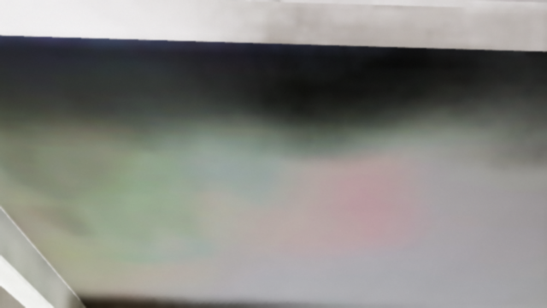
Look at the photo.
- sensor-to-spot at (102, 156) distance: 220 mm
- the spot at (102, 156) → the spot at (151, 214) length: 47 mm
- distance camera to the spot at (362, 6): 130 mm
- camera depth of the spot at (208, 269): 313 mm
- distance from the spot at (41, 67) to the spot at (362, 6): 96 mm
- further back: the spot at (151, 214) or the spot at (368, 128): the spot at (151, 214)
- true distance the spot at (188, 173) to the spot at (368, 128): 69 mm
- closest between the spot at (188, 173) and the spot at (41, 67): the spot at (41, 67)
